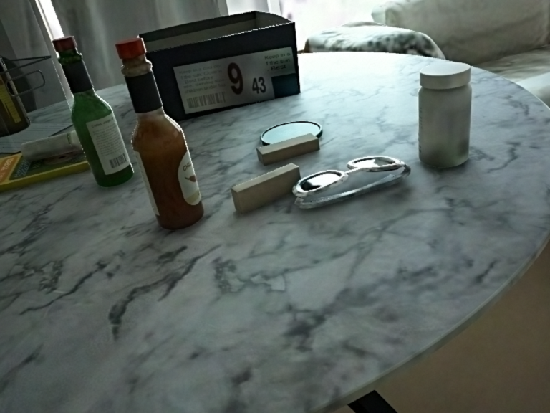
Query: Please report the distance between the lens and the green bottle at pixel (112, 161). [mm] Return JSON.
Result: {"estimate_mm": 554}
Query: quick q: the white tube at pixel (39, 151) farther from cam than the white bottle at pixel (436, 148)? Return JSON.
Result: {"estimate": true}
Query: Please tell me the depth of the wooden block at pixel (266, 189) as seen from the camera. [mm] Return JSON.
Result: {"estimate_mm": 458}
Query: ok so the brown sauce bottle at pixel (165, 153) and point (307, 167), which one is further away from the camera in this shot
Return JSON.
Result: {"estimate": "point (307, 167)"}
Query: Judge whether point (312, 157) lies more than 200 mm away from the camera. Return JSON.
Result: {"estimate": true}
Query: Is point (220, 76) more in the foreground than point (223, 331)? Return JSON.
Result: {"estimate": false}
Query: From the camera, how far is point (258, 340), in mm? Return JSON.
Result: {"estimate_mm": 303}
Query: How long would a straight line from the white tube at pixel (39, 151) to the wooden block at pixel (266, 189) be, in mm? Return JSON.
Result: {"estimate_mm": 394}
